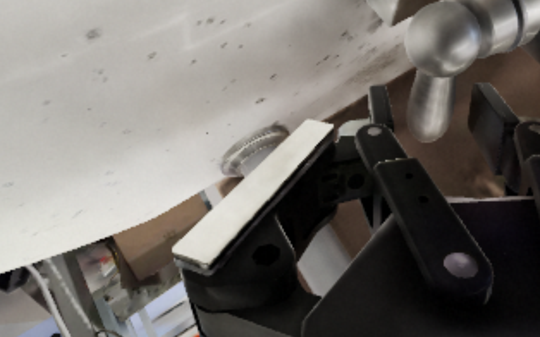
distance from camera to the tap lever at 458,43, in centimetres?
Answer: The tap lever at 458,43 appears at a camera distance of 10.3 centimetres.
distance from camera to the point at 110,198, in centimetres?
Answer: The point at 110,198 appears at a camera distance of 19.8 centimetres.
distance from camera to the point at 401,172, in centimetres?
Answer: The point at 401,172 appears at a camera distance of 9.3 centimetres.
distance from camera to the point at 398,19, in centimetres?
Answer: The point at 398,19 appears at a camera distance of 13.8 centimetres.
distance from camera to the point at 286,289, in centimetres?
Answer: The point at 286,289 appears at a camera distance of 8.4 centimetres.
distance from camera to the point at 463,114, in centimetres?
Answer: The point at 463,114 appears at a camera distance of 24.0 centimetres.
